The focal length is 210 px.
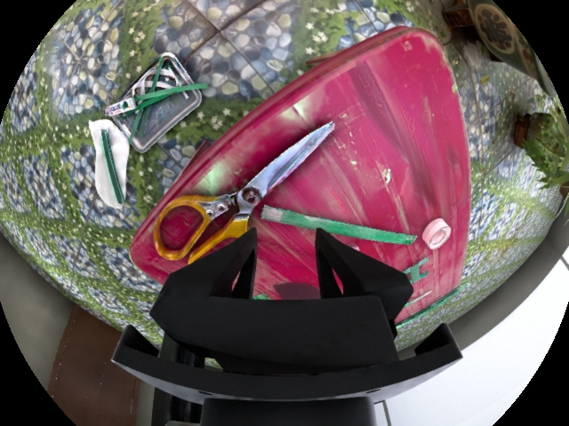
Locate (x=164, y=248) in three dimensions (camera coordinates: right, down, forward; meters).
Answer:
(-0.132, 0.039, 0.196)

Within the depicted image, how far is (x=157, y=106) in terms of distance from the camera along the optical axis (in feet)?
1.63

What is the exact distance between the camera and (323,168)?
16.3cm

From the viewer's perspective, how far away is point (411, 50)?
0.10 metres

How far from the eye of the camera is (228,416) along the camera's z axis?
30 millimetres

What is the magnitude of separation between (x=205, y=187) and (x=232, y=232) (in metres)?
0.05

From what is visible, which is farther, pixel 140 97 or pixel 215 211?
pixel 140 97

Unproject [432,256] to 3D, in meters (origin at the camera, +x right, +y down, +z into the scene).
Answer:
(0.236, 0.070, 0.263)

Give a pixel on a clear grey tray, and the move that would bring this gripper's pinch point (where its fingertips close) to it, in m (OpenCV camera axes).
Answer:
[173,113], offset (-0.345, -0.326, 0.387)

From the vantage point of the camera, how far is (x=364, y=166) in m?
0.17

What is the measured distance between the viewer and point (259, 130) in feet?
0.46

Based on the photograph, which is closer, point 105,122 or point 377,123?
point 377,123

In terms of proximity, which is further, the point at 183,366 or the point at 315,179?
the point at 315,179

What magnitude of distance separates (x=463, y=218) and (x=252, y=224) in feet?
0.97

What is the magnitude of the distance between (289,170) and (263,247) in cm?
9.2

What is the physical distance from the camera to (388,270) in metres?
0.07

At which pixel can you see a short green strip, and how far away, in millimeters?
(377,233), 212 millimeters

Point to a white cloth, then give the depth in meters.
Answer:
(116, 148), 0.514 meters

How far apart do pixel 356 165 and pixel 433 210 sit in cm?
13.2

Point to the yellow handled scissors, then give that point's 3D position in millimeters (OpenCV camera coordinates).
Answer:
(271, 178), at (-10, -26, 155)

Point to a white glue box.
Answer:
[124,104]

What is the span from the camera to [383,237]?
217 millimetres
